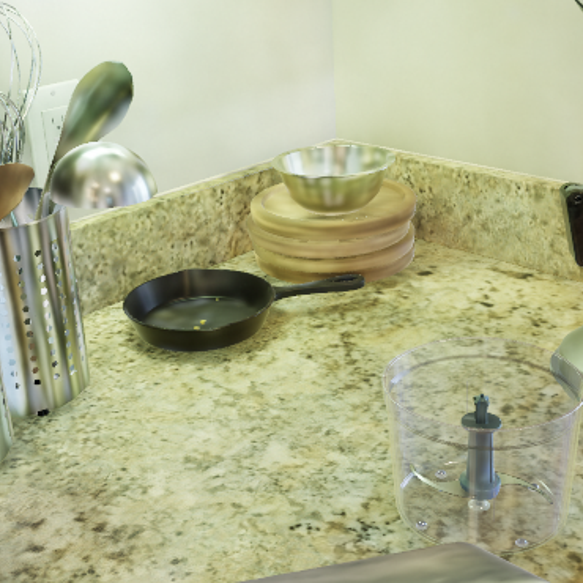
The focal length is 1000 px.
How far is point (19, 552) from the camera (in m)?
0.715
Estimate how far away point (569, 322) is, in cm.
99.4
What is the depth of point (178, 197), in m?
1.148
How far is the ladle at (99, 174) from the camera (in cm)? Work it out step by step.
Physical span ≈ 8.0 cm
Opposite edges: (50, 182), (149, 168)
Span in pixels = √((149 − 50)² + (182 − 168)²) = 100 px
Depth = focal length × physical span / span in pixels = 1000 × 8.0 / 100 = 80.0 cm
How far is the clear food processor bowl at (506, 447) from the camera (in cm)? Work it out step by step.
Physical span ≈ 12.1 cm
Opposite edges: (389, 429), (574, 458)
Span in pixels = √((574 − 389)² + (458 − 429)²) = 187 px
Depth = focal length × physical span / span in pixels = 1000 × 12.1 / 187 = 64.7 cm
